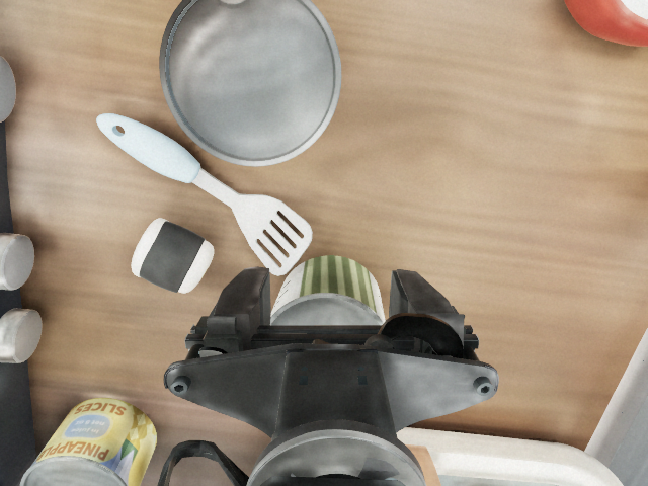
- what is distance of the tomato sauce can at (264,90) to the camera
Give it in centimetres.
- 16.0 cm
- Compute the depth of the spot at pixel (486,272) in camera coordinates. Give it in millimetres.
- 265 mm
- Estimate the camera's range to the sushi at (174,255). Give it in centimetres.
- 22.7 cm
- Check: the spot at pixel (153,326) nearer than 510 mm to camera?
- yes
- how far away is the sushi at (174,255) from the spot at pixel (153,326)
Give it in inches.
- 2.9 in
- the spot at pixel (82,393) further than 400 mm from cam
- no
